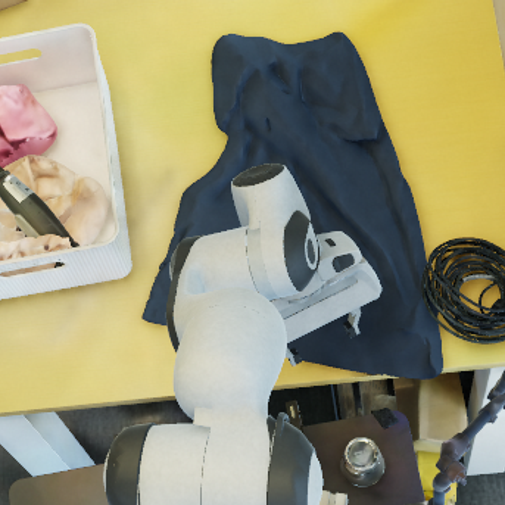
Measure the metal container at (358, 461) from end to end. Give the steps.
True size ≈ 6.2 cm
Edge pixels: (340, 462), (384, 462)
Size in the image = 384 - 340 = 44 px
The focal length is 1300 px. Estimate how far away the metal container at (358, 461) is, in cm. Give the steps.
Depth = focal length * true size / size in the image = 1300 * 6.2 / 44 = 183.2 cm
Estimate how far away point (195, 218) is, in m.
2.043
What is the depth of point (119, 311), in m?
2.027
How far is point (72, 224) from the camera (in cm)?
204.6
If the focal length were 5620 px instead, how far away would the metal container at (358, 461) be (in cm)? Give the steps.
Depth = focal length * true size / size in the image = 5620 * 6.2 / 44 = 791.9 cm
